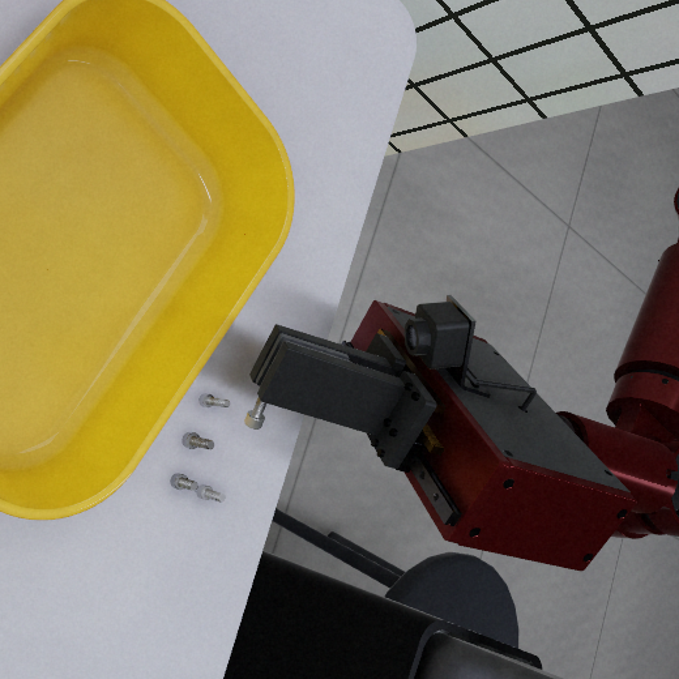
sensor-to-yellow plastic tray at (x=37, y=362) distance (m): 0.416
spatial distance the point at (x=568, y=405) to the yellow plastic tray at (x=37, y=362) (m): 1.817
lens-to-point at (x=568, y=405) distance (m): 2.064
closer one (the point at (x=474, y=496), the point at (x=166, y=468)): point at (x=474, y=496)
